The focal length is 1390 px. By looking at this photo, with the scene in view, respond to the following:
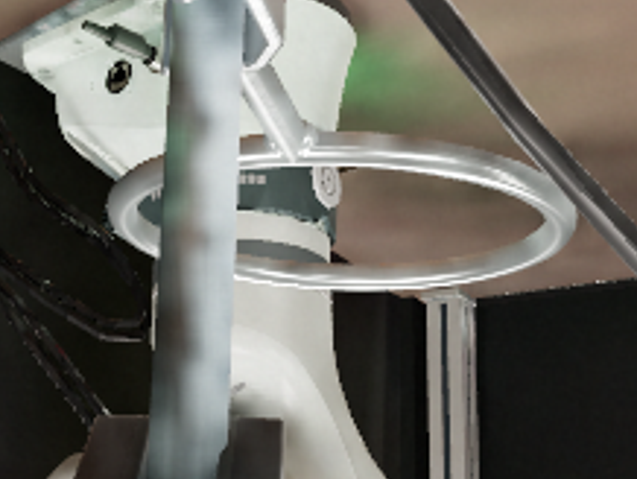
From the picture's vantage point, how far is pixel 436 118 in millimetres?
1095

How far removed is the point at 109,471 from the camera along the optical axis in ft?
0.487

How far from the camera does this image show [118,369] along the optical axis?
1066mm

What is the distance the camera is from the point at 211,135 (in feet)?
0.527

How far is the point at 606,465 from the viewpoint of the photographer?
57.41 inches

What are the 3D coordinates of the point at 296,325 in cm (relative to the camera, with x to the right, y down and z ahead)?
(-1.3, 5.1, 81.7)

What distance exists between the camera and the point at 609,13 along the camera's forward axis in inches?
36.79

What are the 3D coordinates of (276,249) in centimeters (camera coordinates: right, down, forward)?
(-2.5, 0.6, 82.3)

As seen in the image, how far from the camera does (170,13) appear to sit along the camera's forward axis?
0.577 feet

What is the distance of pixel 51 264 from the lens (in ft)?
3.305

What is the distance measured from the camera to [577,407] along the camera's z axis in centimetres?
149.0

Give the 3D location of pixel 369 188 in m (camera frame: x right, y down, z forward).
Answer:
(0.045, -0.045, 1.237)
